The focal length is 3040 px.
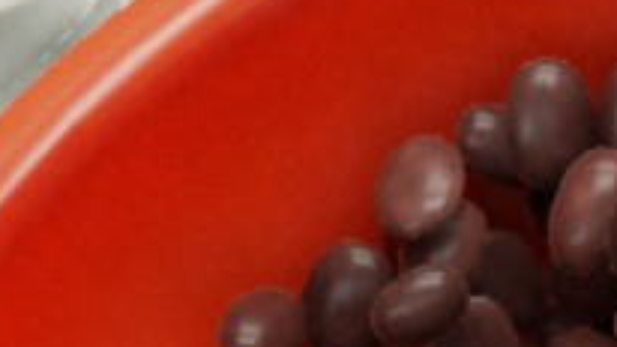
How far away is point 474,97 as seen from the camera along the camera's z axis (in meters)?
0.304

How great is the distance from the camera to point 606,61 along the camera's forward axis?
30.2 centimetres

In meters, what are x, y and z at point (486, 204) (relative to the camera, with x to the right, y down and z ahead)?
(0.018, 0.003, 0.306)

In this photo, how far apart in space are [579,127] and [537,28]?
13mm

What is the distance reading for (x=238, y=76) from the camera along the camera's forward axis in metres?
0.296

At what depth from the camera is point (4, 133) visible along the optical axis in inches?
11.40

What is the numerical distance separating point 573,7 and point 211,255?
0.043m

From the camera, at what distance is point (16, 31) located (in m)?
0.341

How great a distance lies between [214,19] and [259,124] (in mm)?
12

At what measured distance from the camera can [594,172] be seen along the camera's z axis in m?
0.290

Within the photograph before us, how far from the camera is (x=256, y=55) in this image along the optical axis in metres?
0.296

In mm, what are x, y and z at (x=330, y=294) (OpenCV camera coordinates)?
(2, 12, 297)

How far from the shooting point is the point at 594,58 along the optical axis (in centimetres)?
30.3

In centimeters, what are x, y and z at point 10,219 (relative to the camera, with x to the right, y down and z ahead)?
(-2.8, 0.4, 28.6)

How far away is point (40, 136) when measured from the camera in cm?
28.9
